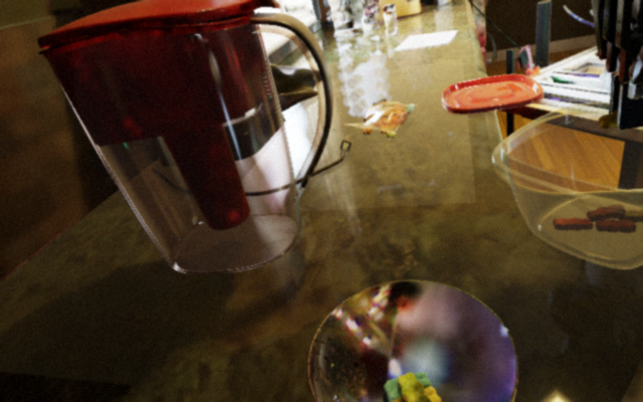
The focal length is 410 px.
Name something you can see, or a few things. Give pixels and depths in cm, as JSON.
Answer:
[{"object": "red plastic lid", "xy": [511, 94], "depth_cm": 68.5}, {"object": "yellow gummy sweet", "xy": [414, 388], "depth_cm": 26.4}, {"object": "water filter pitcher", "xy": [201, 212], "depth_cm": 39.5}, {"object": "green gummy sweet", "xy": [394, 388], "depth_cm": 27.6}, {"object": "white paper sheet", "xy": [429, 37], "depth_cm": 122.6}]

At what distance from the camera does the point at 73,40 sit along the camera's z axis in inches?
12.65

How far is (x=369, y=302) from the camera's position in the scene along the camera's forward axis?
298 millimetres

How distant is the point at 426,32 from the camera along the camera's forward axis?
1310mm

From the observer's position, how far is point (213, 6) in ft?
1.065

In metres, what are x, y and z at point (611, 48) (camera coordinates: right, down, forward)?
(0.225, -0.118, 0.318)

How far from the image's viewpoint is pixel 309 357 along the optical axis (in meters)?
0.255

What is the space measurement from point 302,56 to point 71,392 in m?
1.282

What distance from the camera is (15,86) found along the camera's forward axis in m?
0.581

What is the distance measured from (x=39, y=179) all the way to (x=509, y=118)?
107.1cm

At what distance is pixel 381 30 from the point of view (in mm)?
1527

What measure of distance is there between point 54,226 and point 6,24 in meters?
0.296

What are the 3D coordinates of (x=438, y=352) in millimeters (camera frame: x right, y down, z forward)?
(83, 107, 290)

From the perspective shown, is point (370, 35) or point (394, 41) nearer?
point (394, 41)

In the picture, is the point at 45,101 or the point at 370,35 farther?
the point at 370,35

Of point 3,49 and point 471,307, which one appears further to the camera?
point 3,49

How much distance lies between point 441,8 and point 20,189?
5.235 feet

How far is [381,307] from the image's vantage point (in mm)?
301
